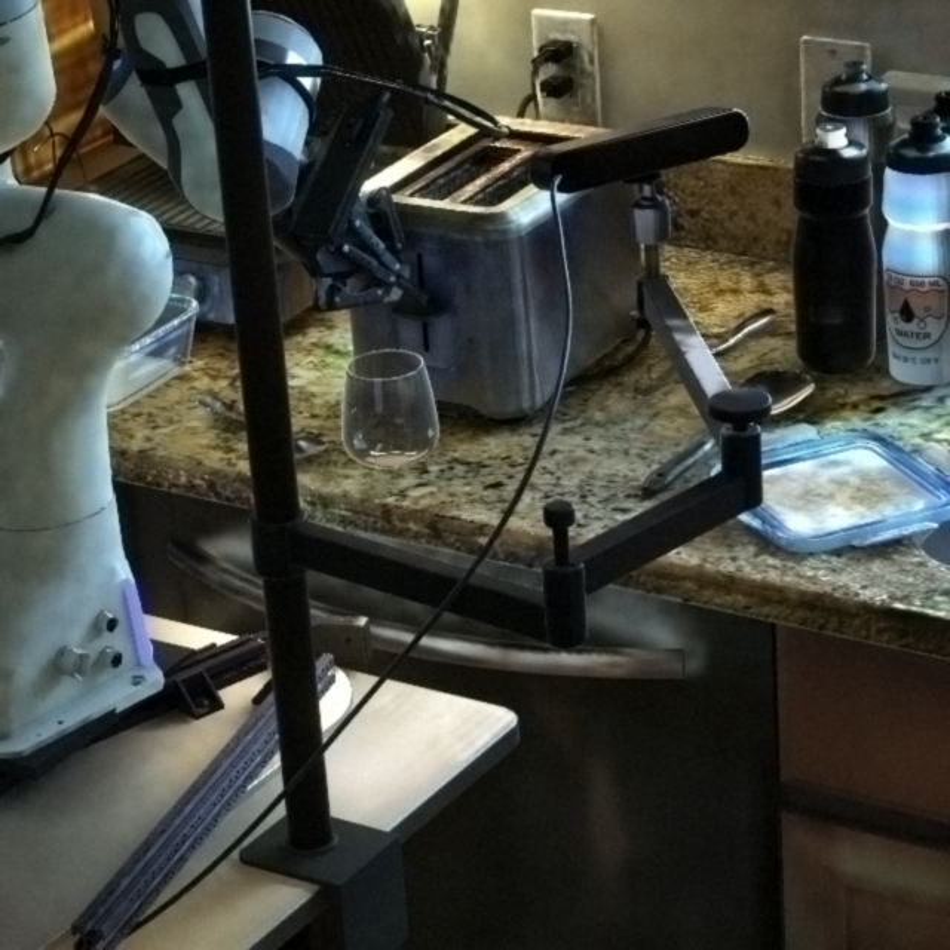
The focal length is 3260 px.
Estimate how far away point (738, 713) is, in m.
2.654
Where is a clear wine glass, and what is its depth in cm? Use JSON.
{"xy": [389, 383], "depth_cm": 273.9}
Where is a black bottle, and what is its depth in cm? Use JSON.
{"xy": [845, 294], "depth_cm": 286.8}
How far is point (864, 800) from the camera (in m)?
2.605
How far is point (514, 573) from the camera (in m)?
2.743
